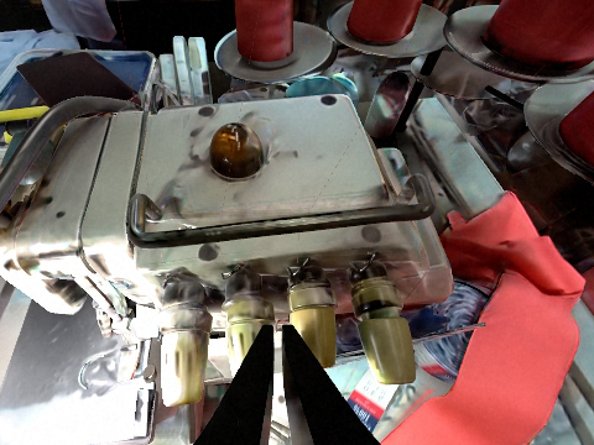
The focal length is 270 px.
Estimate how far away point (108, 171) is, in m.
0.13
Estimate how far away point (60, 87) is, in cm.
28.6
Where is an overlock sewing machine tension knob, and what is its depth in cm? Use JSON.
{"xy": [180, 360], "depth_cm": 10.3}
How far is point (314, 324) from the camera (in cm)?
10.7
